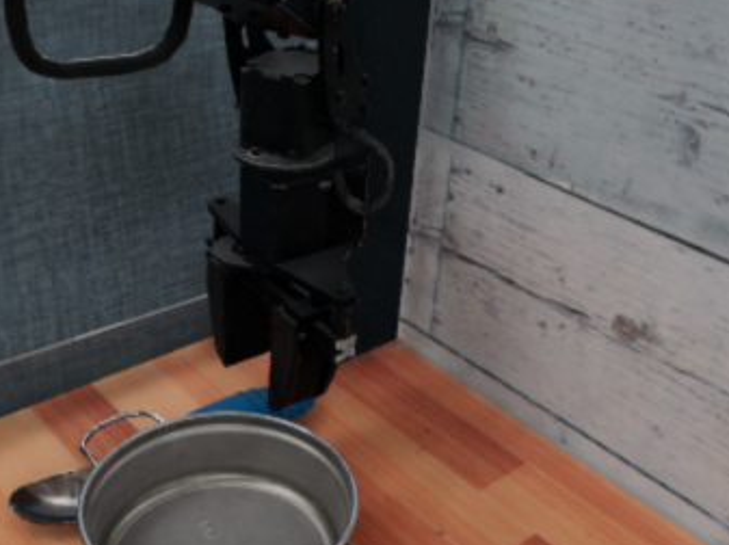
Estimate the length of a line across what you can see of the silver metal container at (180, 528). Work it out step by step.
Actual size ≈ 9.3 cm
Opposite edges: (77, 532), (352, 532)
Size in pixels = 352 − 77 = 275 px
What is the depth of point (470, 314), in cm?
47.7
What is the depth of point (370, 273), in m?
0.490
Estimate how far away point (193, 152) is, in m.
0.520
